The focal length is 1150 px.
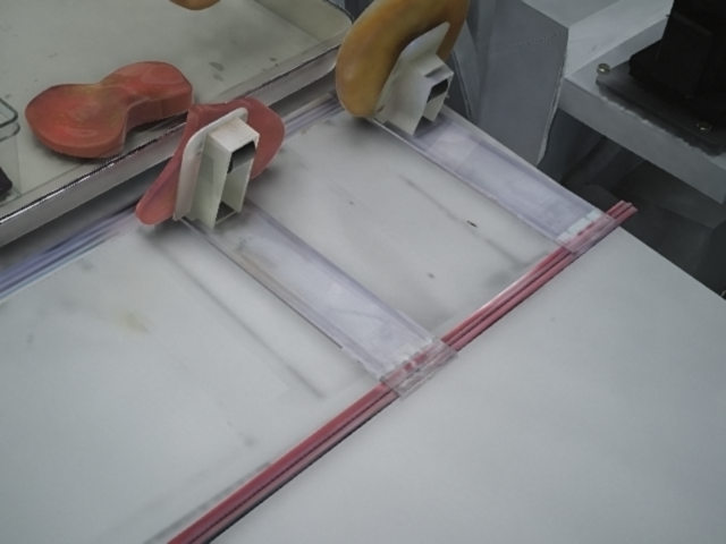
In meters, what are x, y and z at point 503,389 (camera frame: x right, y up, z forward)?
(0.064, -0.054, 0.528)

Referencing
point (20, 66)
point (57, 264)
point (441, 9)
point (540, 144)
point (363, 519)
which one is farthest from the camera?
point (540, 144)

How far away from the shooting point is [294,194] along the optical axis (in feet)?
2.008

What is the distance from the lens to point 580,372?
0.539 m

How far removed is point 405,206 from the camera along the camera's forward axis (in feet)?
2.009

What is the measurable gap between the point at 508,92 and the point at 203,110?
0.416 metres

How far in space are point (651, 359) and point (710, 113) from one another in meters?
0.152

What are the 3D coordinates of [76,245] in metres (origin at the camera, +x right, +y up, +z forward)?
(-0.142, 0.013, 0.568)

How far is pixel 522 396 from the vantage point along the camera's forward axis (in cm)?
52.6

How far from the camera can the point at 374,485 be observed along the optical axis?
1.590ft

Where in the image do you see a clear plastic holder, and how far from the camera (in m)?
(276, 251), 0.574 m

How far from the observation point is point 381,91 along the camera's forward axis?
25.01 inches

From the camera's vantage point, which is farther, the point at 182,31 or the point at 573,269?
the point at 182,31

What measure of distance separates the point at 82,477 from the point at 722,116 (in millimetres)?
377

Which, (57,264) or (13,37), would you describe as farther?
(13,37)

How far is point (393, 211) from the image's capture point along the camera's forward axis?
23.97 inches

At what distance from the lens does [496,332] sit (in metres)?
0.553

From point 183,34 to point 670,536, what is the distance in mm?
416
